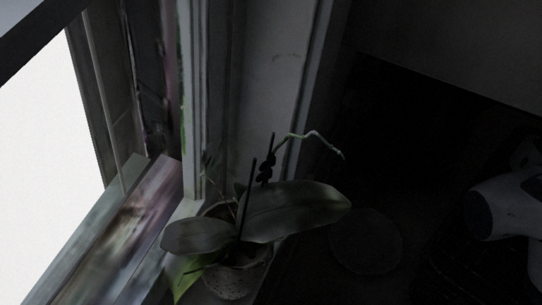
(1) Tell me the distance from the camera to the spot at pixel 358,219.
Solution: 103.1 centimeters
(2) Which object lies further away from the lens, the potted orchid near 246,225 or the spot at pixel 532,129?
Solution: the spot at pixel 532,129
(3) Please verify whether the lens is less than 30 centimeters from the spot at pixel 245,17.
Solution: nope
